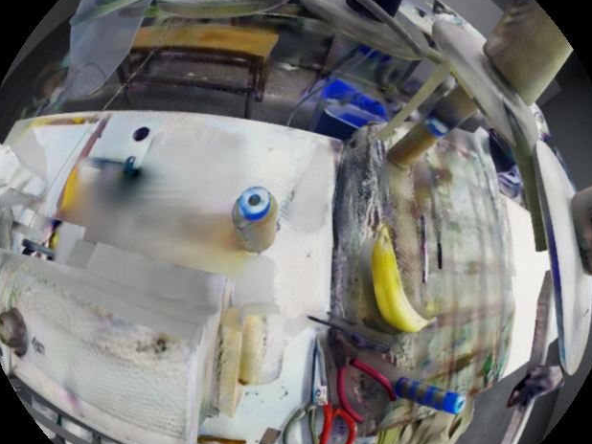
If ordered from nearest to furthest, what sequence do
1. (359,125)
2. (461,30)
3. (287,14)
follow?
(461,30)
(287,14)
(359,125)

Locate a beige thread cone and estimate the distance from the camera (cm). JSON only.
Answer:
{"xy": [260, 213], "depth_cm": 20.7}

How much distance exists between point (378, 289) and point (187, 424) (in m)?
0.274

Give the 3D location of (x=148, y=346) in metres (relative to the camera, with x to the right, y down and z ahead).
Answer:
(-0.069, 0.057, 0.077)

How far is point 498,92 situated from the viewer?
3.79 inches

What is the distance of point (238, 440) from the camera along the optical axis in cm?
20.6

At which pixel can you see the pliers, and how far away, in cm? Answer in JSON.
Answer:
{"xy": [341, 344], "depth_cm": 26.7}

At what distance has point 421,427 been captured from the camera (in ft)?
1.376

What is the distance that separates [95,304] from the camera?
0.250 ft

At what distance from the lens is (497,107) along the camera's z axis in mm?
91

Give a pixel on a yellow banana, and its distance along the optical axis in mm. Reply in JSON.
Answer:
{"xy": [400, 307], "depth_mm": 272}

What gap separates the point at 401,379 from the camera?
0.273 metres

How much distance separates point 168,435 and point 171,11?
286 mm

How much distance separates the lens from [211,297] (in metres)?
0.168

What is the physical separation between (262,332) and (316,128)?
1.060 meters

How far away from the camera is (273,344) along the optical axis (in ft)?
0.594

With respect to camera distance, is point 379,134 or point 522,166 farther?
point 379,134

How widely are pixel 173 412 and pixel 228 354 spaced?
8.7cm

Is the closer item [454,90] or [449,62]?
[449,62]

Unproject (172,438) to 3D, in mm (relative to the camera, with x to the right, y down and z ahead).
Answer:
(-59, 103, 60)
